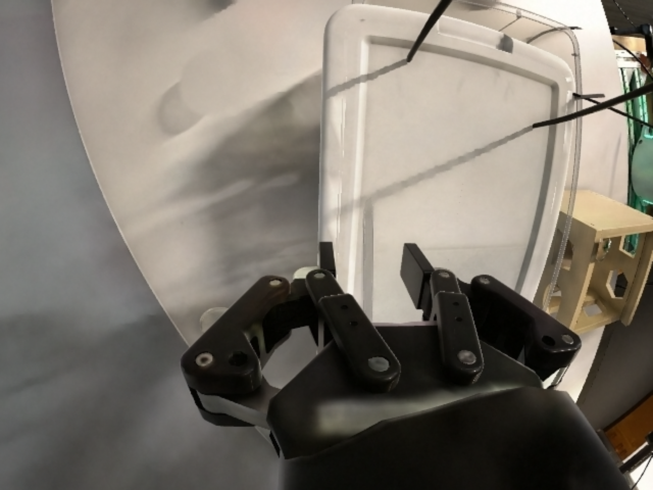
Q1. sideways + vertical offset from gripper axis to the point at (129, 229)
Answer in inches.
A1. Left by 10.8 in / down by 1.4 in

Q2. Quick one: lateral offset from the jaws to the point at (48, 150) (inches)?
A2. Left by 13.1 in

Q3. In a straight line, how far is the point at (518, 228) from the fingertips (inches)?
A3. ~5.5 in

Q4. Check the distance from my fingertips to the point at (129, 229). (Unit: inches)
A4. ~12.6 in

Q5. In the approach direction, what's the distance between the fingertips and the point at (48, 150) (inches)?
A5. ~3.7 in

